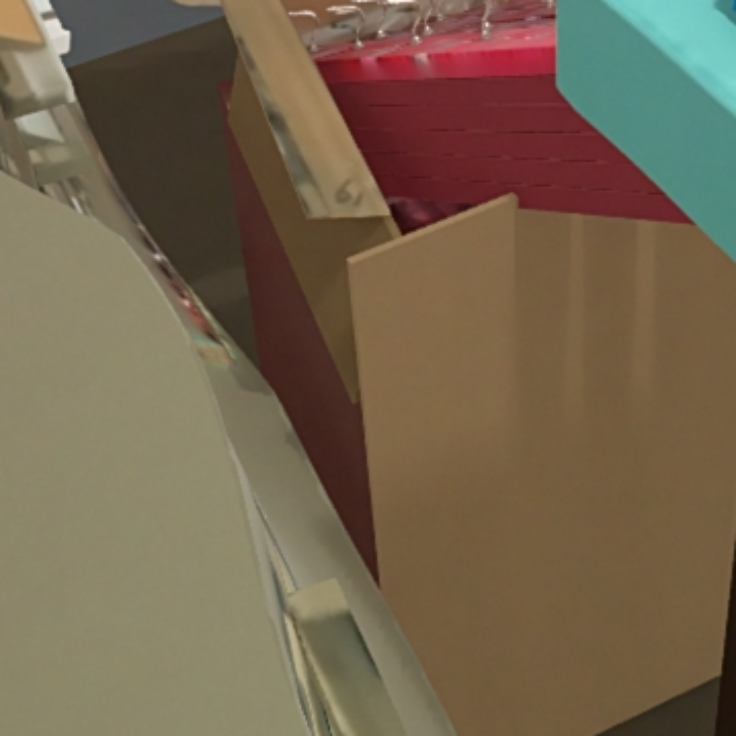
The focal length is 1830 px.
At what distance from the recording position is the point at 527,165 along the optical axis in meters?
1.180

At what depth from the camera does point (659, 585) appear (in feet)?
5.193

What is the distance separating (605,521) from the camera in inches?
58.54

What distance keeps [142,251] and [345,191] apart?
39.1 centimetres

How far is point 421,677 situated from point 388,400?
19.8 cm

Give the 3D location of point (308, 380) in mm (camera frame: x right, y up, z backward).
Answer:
(-48, -10, -1487)

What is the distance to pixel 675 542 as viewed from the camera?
5.097ft

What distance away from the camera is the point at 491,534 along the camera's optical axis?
1.424m

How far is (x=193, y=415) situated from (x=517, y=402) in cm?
65.4

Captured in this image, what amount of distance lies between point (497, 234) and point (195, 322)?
36.1cm

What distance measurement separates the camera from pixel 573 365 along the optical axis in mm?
1345

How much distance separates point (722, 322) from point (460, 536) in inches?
9.99

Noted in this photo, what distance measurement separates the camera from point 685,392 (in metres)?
1.431

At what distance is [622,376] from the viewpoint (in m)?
1.380

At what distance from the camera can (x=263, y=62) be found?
1.310 meters

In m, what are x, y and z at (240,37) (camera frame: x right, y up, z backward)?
(-0.092, 0.238, -1.321)

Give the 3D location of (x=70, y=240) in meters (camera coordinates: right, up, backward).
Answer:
(-0.130, 0.056, -0.799)
